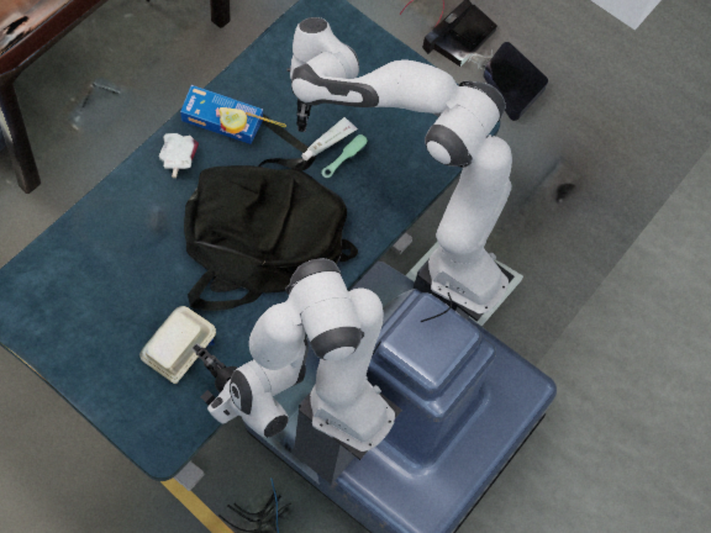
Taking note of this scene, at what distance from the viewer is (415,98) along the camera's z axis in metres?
2.848

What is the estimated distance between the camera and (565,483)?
157.11 inches

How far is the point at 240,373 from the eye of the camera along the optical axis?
2920 millimetres

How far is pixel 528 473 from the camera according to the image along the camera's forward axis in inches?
157.29

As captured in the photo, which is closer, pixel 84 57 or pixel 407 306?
pixel 407 306

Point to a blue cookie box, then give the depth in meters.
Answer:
(201,111), 3.540 meters

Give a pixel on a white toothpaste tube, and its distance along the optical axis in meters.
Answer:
(330, 137), 3.575 meters

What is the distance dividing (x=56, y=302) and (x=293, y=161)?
2.469ft

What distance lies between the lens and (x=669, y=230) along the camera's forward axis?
173.68 inches

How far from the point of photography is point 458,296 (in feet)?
11.157

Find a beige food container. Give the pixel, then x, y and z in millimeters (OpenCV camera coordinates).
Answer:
[164,343], at (-483, 195, 3226)

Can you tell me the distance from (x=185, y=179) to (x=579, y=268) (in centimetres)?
149.7

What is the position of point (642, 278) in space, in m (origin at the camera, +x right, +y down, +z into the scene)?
(0.980, 0.040, 4.322)

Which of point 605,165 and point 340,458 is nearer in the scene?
point 340,458

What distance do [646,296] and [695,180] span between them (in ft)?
1.682

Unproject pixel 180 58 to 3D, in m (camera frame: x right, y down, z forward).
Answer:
(-0.625, -0.744, 4.556)

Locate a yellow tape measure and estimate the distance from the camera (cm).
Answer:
[232, 125], 349.0 cm

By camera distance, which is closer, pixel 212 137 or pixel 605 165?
pixel 212 137

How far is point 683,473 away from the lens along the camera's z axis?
403.4cm

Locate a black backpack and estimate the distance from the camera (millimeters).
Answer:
(278, 211), 3438 millimeters

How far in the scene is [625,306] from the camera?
427.1 cm

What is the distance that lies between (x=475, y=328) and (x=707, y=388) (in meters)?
1.195
